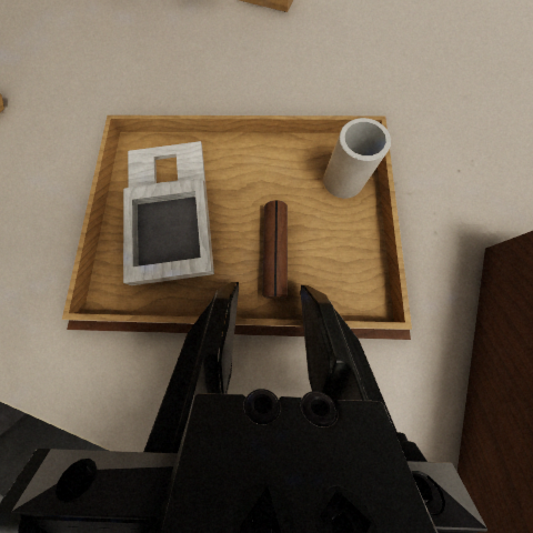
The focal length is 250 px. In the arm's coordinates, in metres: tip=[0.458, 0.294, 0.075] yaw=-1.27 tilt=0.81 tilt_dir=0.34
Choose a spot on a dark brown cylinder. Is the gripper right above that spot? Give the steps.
Dark brown cylinder: pixel (271, 239)
Where the gripper would land: (269, 289)
Offset right in the picture: about 0.000 m
Offset up in the picture: about 0.024 m
Picture right, in the arm's axes = (cos(yaw), sin(yaw)) = (cos(-1.27), sin(-1.27)) = (0.296, -0.955)
Picture up, in the arm's axes = (-sin(yaw), cos(yaw)) = (0.955, 0.296)
Move = offset right * picture right + offset up * picture up = 0.000 * (0.296, -0.955) + 0.024 * (0.955, 0.296) = (0.023, 0.007) m
Goal = tip + move = (0.458, 0.294) + (0.023, 0.007) = (0.481, 0.301) m
Length of the move = sqrt(0.023^2 + 0.007^2) = 0.024 m
Lined up (within 0.02 m)? 0.024 >= 0.02, so no
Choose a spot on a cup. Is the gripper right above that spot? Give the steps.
Cup: pixel (354, 164)
Where the gripper would land: (269, 289)
Offset right in the picture: about 0.038 m
Offset up in the picture: about 0.056 m
Picture right, in the arm's axes = (cos(yaw), sin(yaw)) = (cos(-1.27), sin(-1.27)) = (0.296, -0.955)
Picture up, in the arm's axes = (-sin(yaw), cos(yaw)) = (0.955, 0.296)
Move = offset right * picture right + offset up * picture up = 0.038 * (0.296, -0.955) + 0.056 * (0.955, 0.296) = (0.065, -0.020) m
Goal = tip + move = (0.458, 0.294) + (0.065, -0.020) = (0.523, 0.274) m
Length of the move = sqrt(0.065^2 + (-0.020)^2) = 0.068 m
Lined up (within 0.02 m)? 0.068 >= 0.02, so no
